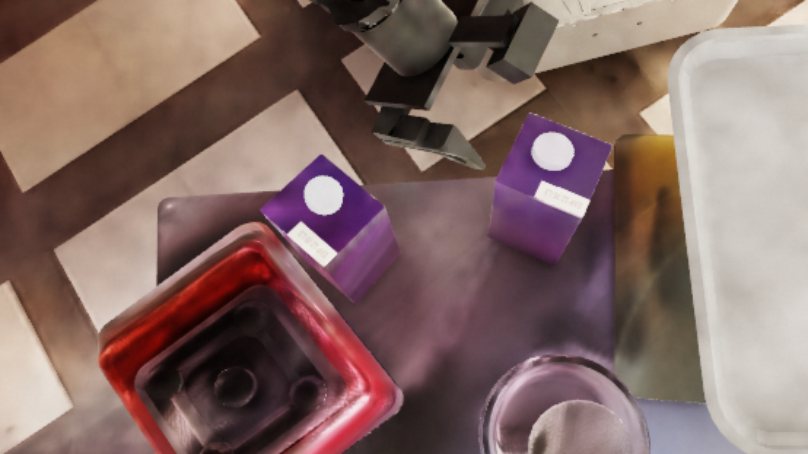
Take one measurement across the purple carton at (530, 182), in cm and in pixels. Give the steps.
Real size ≈ 7.4 cm
Endpoints: (500, 169), (587, 207)
Size in the image = √((587 − 500)² + (207 − 169)²) = 95 px
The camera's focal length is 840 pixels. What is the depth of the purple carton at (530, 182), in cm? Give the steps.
Depth = focal length × real size / size in the image = 840 × 7.4 / 95 = 65.4 cm
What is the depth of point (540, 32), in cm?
51.9
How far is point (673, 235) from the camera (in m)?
0.84
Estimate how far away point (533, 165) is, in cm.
68.5
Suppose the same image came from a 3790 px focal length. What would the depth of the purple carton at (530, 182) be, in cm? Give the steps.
Depth = focal length × real size / size in the image = 3790 × 7.4 / 95 = 295.2 cm
